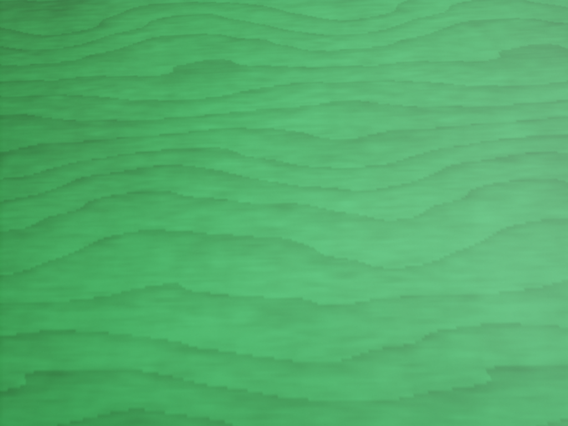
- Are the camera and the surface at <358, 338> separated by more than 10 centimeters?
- No
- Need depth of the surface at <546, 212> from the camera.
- About 9.7 centimeters
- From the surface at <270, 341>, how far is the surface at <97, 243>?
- About 3.3 centimeters
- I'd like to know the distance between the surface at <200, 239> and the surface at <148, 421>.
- About 2.9 centimeters
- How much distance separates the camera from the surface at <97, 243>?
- About 10.0 centimeters
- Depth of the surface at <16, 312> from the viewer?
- About 9.3 centimeters
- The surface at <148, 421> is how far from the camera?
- About 8.2 centimeters
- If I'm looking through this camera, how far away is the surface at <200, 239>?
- About 9.8 centimeters
